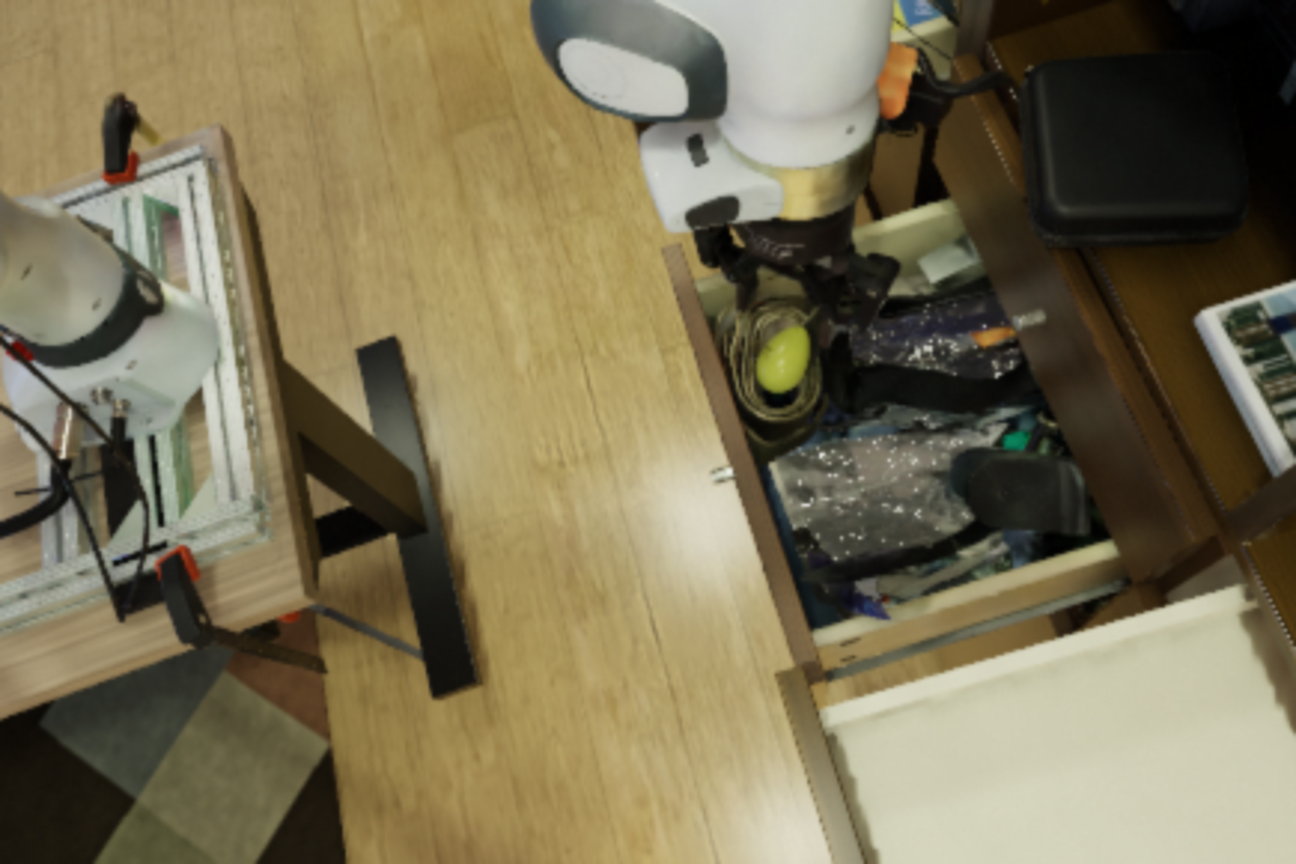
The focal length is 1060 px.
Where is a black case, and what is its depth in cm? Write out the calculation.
Position in the image: (1088, 129)
Endpoints: (1127, 53), (1140, 247)
Apparent span = sqrt((1140 - 1127)**2 + (247 - 53)**2) = 194 px
Physical span ~ 11.8 cm
Distance = focal length * physical span / apparent span = 1060 * 11.8 / 194 = 64.5 cm
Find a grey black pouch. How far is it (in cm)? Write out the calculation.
Position in the image: (1023, 493)
Endpoints: (1017, 529), (1024, 450)
Apparent span = sqrt((1024 - 1017)**2 + (529 - 450)**2) = 79 px
Physical span ~ 5.7 cm
Distance = focal length * physical span / apparent span = 1060 * 5.7 / 79 = 76.5 cm
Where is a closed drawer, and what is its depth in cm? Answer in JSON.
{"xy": [1163, 493], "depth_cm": 59.9}
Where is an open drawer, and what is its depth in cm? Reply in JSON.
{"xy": [698, 308], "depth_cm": 81.0}
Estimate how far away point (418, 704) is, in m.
1.694
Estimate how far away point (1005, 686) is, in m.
0.668
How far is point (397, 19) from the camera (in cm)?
222.0
